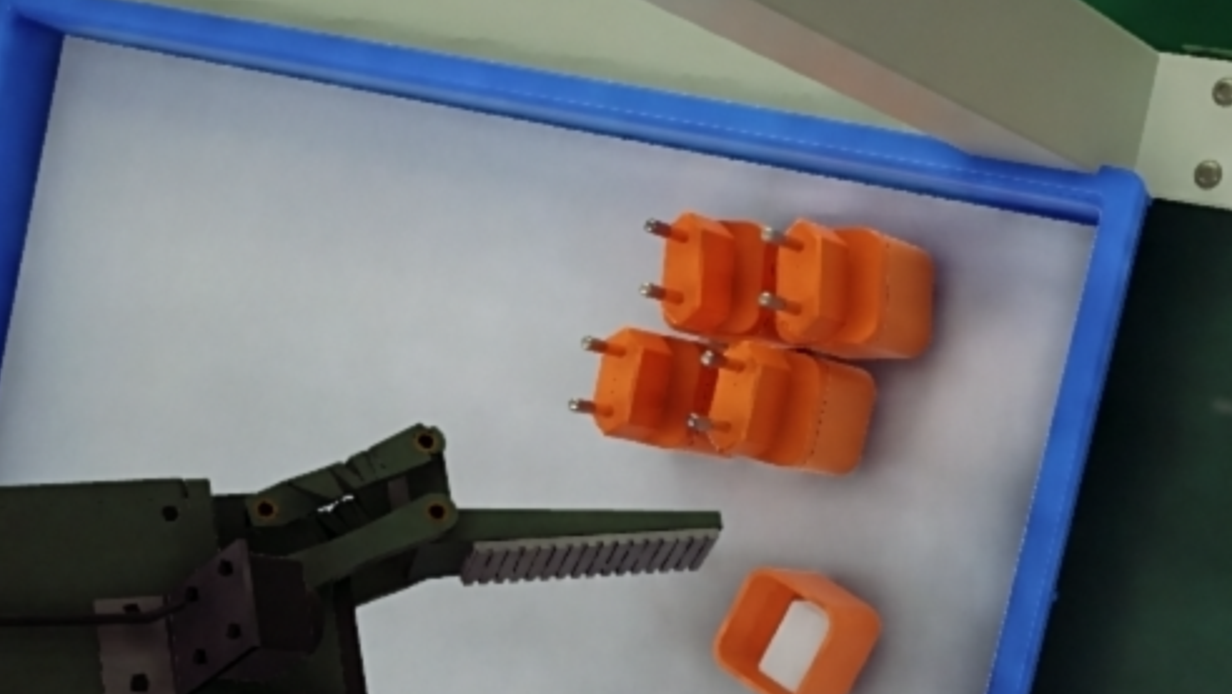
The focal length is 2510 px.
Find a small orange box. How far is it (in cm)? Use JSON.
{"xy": [825, 640], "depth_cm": 71.9}
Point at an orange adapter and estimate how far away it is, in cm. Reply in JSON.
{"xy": [832, 279], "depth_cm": 70.1}
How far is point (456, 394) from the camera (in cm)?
81.7
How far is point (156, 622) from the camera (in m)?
0.602
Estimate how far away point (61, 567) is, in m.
0.602
